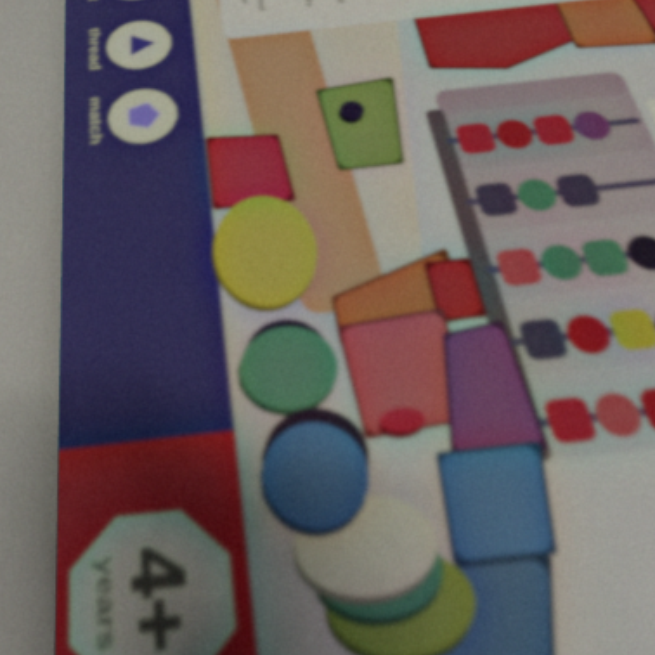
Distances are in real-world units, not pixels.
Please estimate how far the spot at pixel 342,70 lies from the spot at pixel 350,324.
50 mm.
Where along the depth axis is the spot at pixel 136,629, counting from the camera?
79 mm.
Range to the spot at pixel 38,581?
108 mm.
